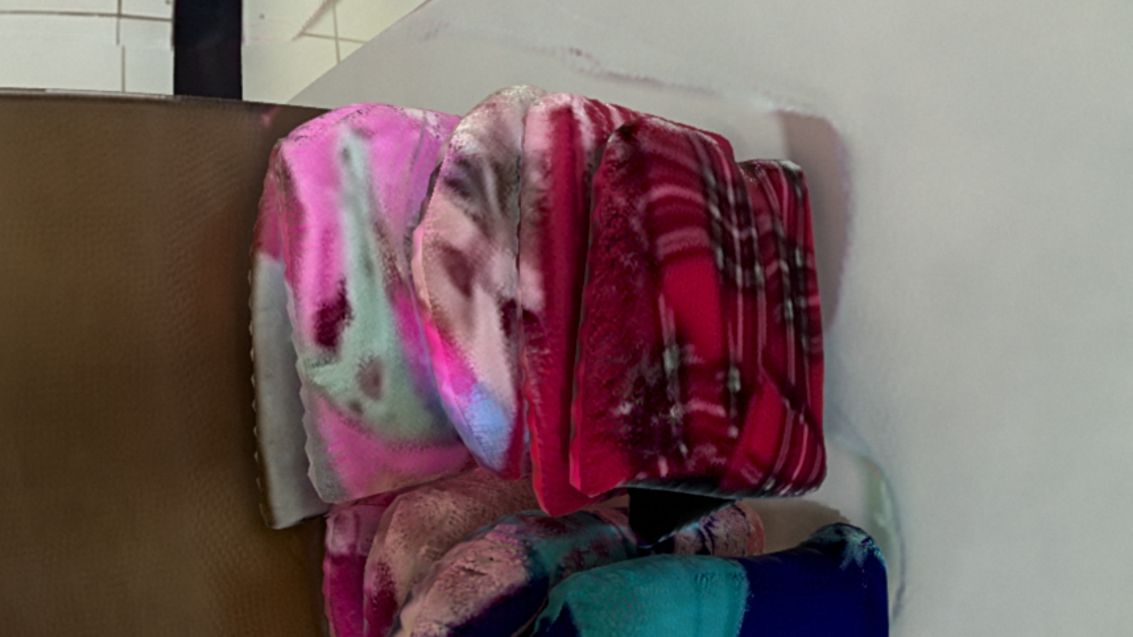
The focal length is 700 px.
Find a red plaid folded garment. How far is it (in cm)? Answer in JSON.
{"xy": [678, 268], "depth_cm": 21.6}
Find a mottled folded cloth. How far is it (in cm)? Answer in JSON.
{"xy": [478, 248], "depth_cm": 22.9}
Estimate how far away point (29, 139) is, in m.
0.22
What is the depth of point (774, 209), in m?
0.28
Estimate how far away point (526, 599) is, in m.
0.21
